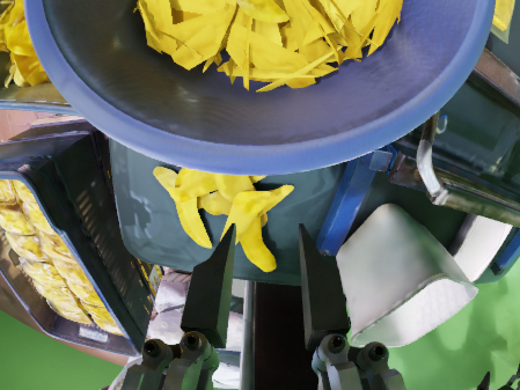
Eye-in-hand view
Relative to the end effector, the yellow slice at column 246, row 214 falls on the left.
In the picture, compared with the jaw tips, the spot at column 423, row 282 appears lower.
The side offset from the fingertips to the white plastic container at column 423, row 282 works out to 13.7 centimetres right.
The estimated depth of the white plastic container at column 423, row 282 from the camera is 19.2 centimetres.
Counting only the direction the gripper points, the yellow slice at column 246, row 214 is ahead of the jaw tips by 12.0 centimetres.
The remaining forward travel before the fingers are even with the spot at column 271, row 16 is 7.4 centimetres.
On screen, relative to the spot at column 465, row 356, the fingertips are higher.
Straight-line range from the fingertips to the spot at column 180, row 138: 6.0 centimetres.
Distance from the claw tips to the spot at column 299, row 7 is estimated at 13.5 centimetres.
